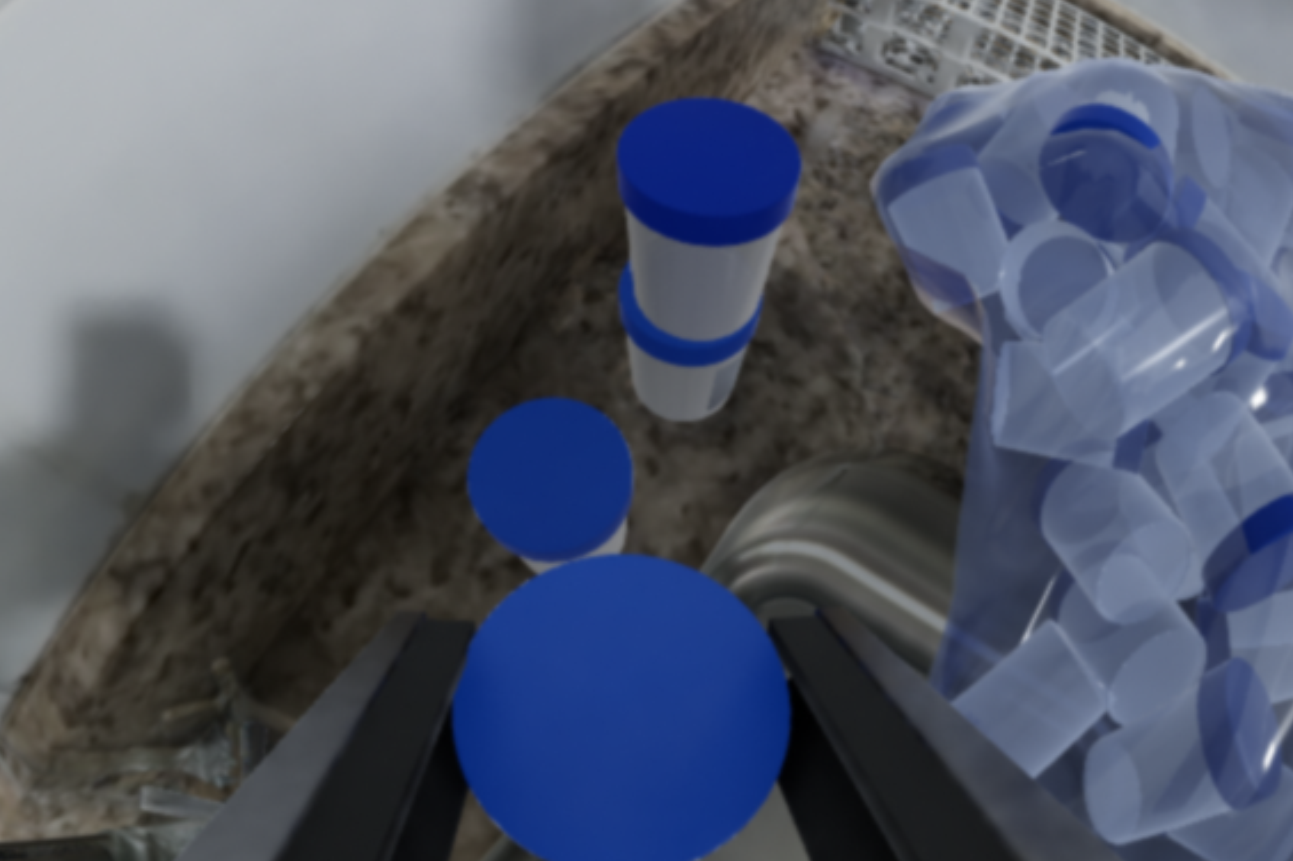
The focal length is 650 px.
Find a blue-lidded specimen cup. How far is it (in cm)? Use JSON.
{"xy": [687, 298], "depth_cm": 16.9}
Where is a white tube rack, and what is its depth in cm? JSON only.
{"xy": [884, 33], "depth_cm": 31.0}
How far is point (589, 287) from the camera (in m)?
0.271
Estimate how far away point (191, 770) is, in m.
0.189
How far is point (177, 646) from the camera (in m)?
0.164
